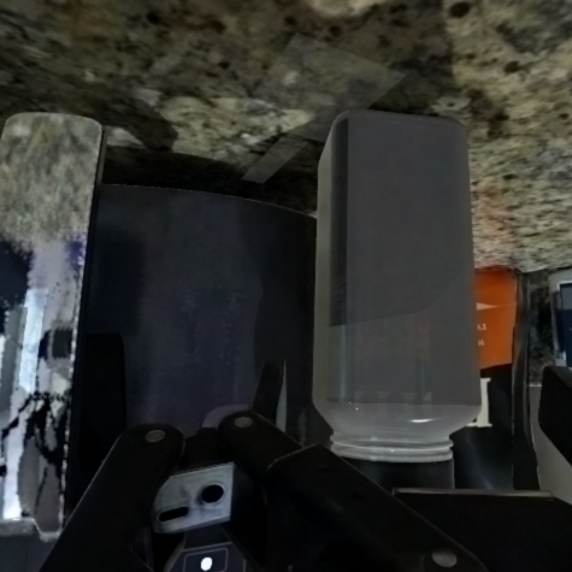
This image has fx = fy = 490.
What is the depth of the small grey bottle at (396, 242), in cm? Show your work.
Physical size ≈ 13.2 cm
Edge pixels: (396, 113), (396, 462)
Apparent size = 462 - 113 = 349 px
Depth = focal length * physical size / apparent size = 490 * 13.2 / 349 = 18.5 cm
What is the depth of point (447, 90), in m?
0.185
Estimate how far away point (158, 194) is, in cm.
21.9
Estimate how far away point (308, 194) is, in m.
0.290
